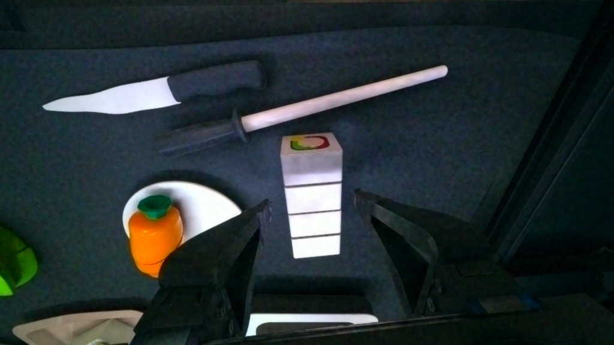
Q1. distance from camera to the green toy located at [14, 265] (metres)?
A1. Looks like 0.171 m.

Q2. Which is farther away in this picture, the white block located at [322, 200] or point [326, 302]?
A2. Probably point [326, 302].

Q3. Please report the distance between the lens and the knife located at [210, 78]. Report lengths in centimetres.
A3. Looks like 11.8 cm.

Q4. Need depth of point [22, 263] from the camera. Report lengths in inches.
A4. Depth: 6.9 in.

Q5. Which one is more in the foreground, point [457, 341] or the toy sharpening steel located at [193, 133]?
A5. Point [457, 341], I think.

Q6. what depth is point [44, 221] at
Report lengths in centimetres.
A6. Roughly 17.0 cm from the viewpoint.

